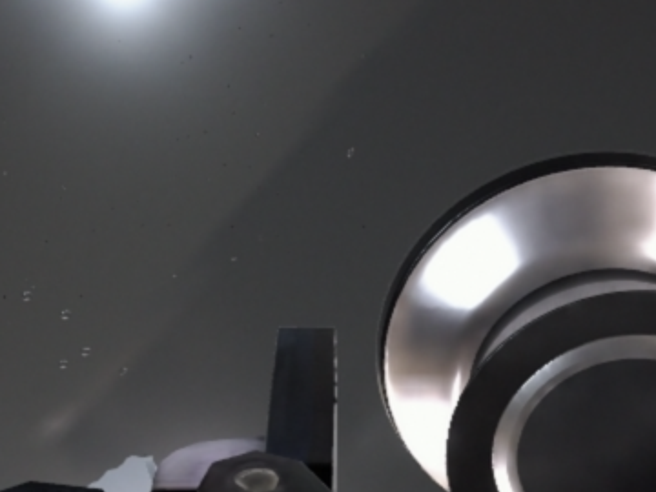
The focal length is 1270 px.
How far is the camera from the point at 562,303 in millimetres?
155

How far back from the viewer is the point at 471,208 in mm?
173

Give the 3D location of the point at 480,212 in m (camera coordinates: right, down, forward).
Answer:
(0.021, -0.005, 0.172)

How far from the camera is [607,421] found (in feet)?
0.518

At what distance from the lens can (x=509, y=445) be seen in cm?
15.9

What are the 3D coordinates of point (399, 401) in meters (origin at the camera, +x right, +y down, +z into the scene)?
(0.010, 0.023, 0.184)

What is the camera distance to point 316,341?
6.18 inches

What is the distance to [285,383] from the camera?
0.146m

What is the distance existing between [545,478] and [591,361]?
0.059 ft

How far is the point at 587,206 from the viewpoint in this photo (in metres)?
0.170

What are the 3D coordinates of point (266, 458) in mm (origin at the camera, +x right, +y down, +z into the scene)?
(-6, 21, 124)

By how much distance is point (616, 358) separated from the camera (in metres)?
0.154

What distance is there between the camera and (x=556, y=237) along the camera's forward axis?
0.170m

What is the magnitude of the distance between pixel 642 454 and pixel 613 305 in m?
0.022
